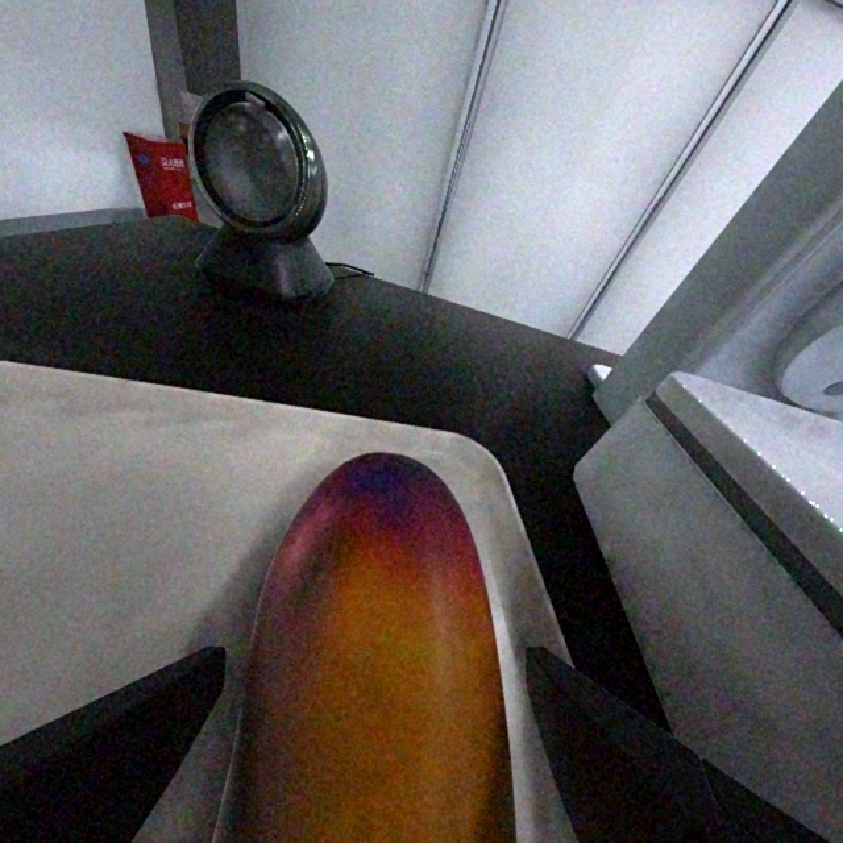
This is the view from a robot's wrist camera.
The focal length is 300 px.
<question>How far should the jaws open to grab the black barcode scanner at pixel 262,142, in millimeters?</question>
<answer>The real width of the black barcode scanner at pixel 262,142 is roughly 91 mm.</answer>
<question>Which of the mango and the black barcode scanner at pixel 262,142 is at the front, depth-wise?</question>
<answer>Checking the mango against the black barcode scanner at pixel 262,142, the one with less depth is the mango.</answer>
